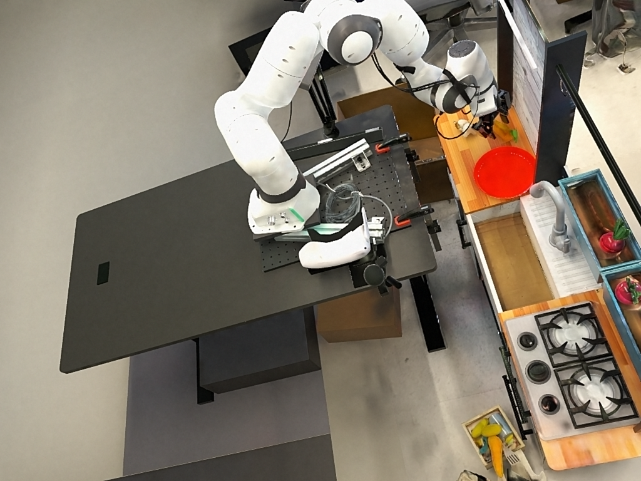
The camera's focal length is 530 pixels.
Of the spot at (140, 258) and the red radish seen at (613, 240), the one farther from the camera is the spot at (140, 258).
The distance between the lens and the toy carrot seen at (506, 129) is 1.6 m.
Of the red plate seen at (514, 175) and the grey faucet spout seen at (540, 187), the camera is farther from the red plate.
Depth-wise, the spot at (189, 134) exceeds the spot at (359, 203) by 1.5 m.
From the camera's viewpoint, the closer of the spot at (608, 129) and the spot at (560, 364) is the spot at (560, 364).
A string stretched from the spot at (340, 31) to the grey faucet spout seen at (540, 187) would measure 0.6 m.
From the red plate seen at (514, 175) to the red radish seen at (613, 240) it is 0.4 m.
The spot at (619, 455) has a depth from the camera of 1.2 m.
